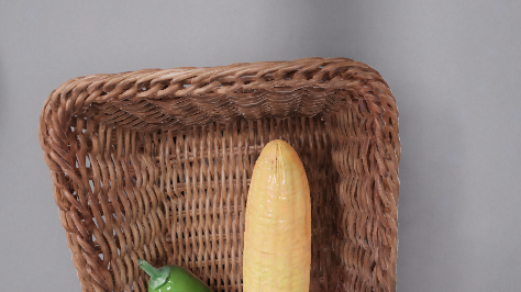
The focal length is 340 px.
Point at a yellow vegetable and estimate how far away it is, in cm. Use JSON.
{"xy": [270, 197], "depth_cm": 20.2}
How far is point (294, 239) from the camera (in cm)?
20.7
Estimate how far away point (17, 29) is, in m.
0.231
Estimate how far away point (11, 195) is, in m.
0.262
